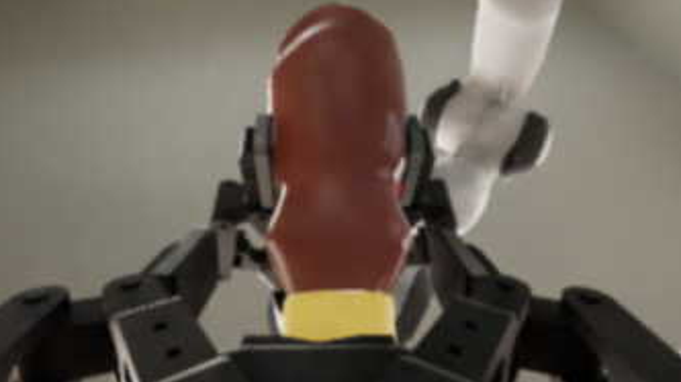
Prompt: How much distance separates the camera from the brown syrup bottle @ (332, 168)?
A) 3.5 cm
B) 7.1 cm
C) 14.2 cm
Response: C) 14.2 cm

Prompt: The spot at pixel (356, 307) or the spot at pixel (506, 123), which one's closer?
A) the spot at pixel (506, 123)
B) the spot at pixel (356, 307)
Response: B) the spot at pixel (356, 307)

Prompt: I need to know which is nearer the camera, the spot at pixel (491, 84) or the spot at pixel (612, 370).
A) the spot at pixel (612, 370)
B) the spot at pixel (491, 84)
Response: A) the spot at pixel (612, 370)

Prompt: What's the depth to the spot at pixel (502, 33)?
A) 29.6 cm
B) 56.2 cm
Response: B) 56.2 cm

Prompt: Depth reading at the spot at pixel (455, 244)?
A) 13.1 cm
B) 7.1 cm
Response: A) 13.1 cm

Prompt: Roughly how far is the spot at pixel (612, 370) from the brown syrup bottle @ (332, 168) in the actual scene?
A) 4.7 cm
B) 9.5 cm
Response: B) 9.5 cm

